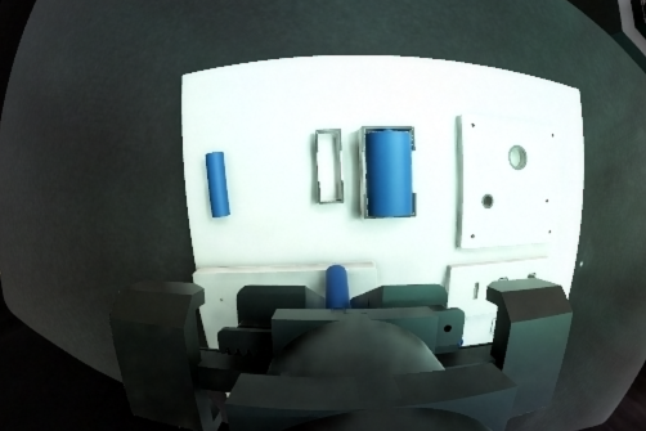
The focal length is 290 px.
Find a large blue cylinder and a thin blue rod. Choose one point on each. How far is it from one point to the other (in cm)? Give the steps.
Large blue cylinder: pixel (391, 196), depth: about 19.0 cm
Thin blue rod: pixel (215, 192), depth: about 20.7 cm
Offset across the image: about 12.7 cm
Depth offset = 20.7 - 19.0 = 1.7 cm
Distance = sqrt(offset across the image^2 + depth offset^2) = sqrt(12.7^2 + 1.7^2) = 12.8 cm
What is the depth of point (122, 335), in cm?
8.3
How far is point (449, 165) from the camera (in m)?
0.217
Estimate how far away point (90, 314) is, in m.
0.256
